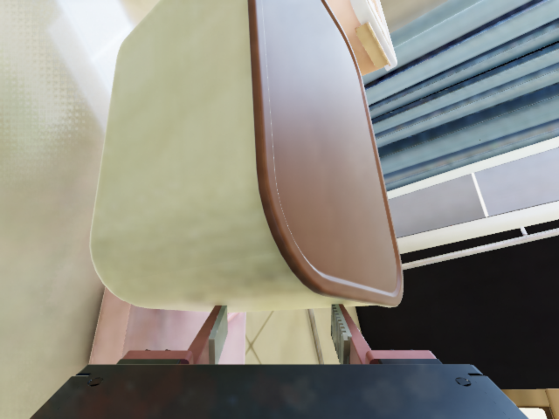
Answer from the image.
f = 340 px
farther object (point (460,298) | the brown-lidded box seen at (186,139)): point (460,298)
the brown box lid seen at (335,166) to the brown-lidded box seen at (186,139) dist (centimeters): 8
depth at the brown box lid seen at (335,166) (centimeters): 19
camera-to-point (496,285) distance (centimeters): 78
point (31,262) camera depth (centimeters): 35
